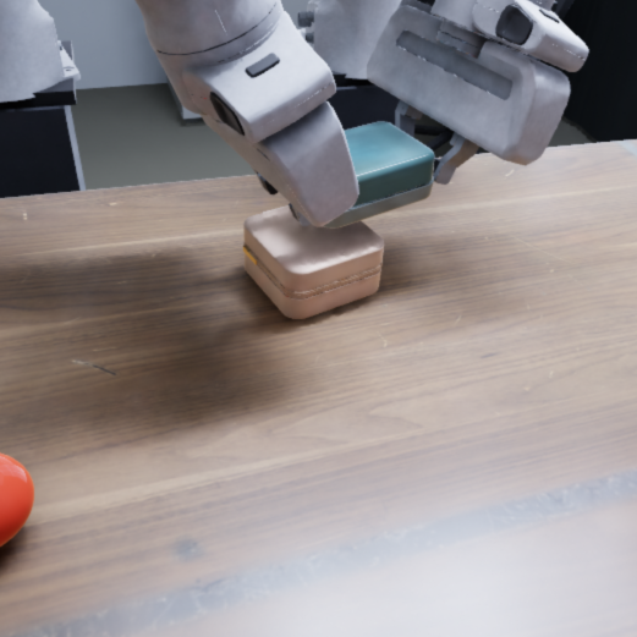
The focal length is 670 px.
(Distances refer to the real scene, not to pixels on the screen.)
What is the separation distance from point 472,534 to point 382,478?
66mm

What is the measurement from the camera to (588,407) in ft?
1.64

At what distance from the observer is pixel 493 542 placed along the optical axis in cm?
41.2

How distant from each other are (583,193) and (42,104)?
0.68 metres

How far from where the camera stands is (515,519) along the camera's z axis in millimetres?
425

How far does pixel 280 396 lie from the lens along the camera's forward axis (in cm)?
49.4

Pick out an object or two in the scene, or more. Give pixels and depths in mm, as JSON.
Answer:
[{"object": "rounded square box", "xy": [346, 254], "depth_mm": 549}]

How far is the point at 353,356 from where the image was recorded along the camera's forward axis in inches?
20.89

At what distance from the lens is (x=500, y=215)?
70.6 centimetres

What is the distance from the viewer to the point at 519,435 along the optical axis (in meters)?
0.48

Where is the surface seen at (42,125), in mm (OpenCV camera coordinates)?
(-362, -253, 871)

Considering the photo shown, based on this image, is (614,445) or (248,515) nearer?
(248,515)

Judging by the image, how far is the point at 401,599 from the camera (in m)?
0.38

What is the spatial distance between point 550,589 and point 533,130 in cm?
31.7

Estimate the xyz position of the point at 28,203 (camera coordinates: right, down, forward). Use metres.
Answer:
(-0.295, -0.117, 0.680)

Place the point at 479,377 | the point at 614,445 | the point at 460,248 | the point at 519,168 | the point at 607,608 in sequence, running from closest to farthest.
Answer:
1. the point at 607,608
2. the point at 614,445
3. the point at 479,377
4. the point at 460,248
5. the point at 519,168

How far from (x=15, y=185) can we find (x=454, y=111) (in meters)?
0.64

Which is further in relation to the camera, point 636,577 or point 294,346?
point 294,346
